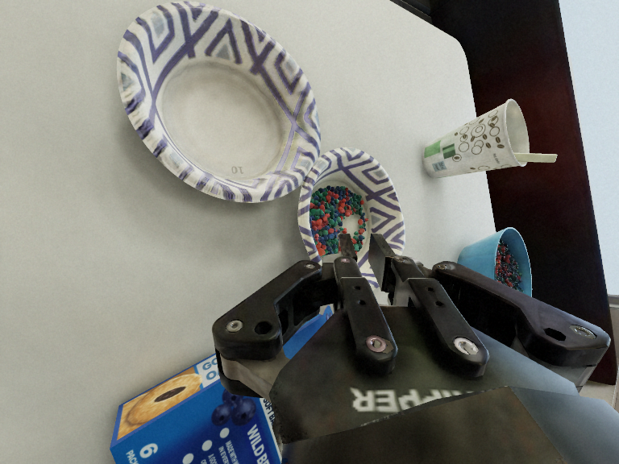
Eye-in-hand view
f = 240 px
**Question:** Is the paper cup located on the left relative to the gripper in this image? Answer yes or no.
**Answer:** no

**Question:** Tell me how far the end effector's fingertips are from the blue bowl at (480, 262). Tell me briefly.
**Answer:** roughly 316 mm

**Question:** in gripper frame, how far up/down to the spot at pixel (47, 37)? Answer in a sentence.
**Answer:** Move the gripper 130 mm up.

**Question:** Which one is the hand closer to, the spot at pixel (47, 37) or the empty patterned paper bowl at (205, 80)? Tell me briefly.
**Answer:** closer: the empty patterned paper bowl at (205, 80)

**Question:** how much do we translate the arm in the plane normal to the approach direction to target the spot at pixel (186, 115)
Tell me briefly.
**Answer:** About 133 mm left and 87 mm up.

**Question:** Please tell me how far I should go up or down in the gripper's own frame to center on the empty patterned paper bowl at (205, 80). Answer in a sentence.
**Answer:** The gripper should go 116 mm up.

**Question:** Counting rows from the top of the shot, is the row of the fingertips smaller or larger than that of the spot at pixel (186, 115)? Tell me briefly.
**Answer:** The row number is larger for the fingertips.

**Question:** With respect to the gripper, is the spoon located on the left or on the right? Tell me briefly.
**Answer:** Right.

